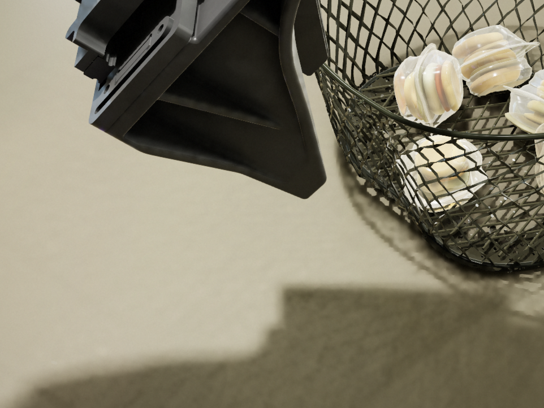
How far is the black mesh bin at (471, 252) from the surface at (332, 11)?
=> It comes to 7.6 inches.
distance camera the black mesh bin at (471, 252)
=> About 25.1 inches from the camera.
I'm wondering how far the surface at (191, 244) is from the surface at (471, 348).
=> Straight line: 5.6 inches.
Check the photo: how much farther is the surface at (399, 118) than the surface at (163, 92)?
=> 5.8 inches behind.
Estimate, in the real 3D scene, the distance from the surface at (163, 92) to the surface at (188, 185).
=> The distance is about 10.6 inches.
